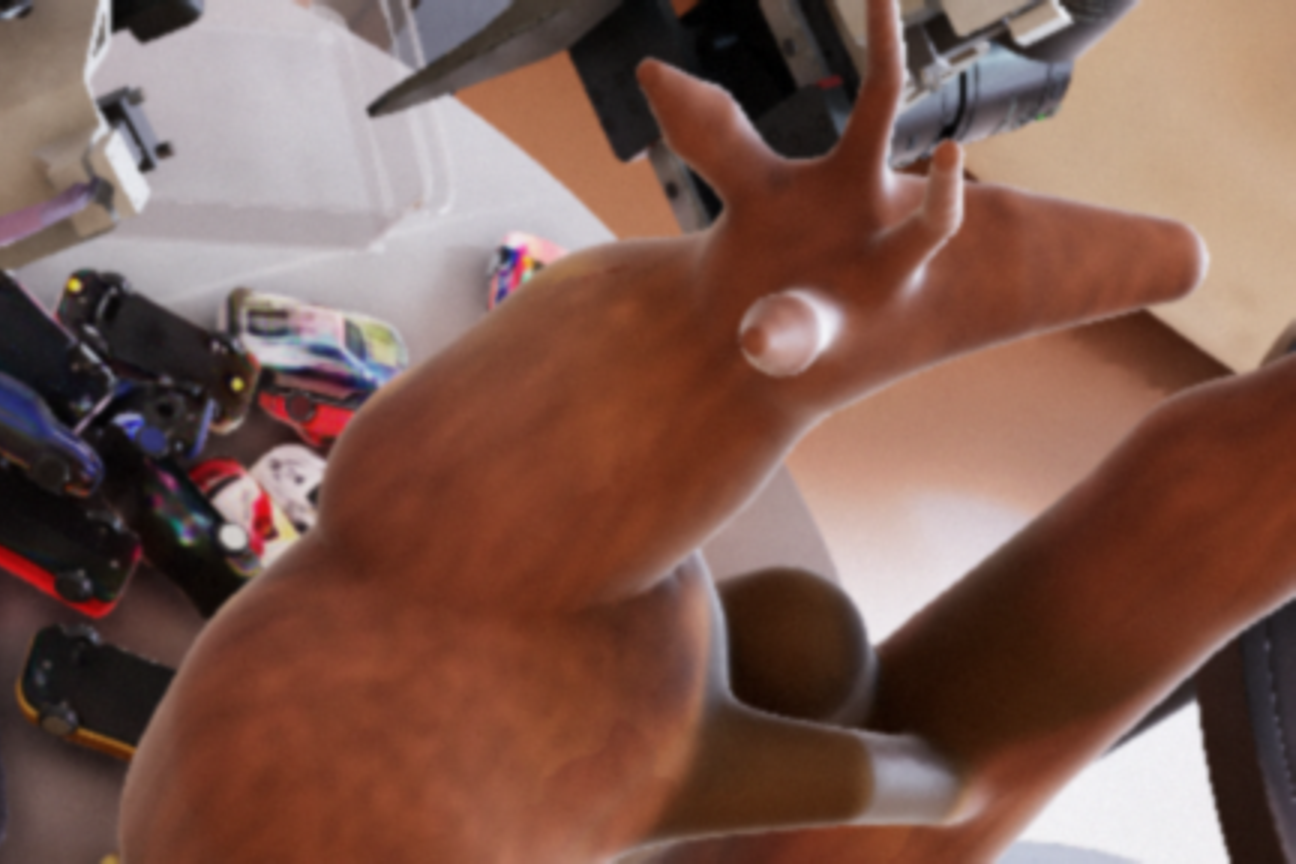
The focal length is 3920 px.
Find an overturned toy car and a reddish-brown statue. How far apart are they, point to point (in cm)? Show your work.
Overturned toy car: at (16, 511), depth ~ 119.9 cm
Reddish-brown statue: at (493, 691), depth ~ 84.8 cm
Gap across the image ~ 15.2 cm
Depth gap = 119.9 - 84.8 = 35.1 cm
Straight-line distance = sqrt(gap across the image**2 + depth gap**2) = sqrt(15.2**2 + 35.1**2) = 38.2 cm
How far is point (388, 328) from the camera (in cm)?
130.9
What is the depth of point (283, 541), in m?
1.233
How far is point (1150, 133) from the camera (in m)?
1.938
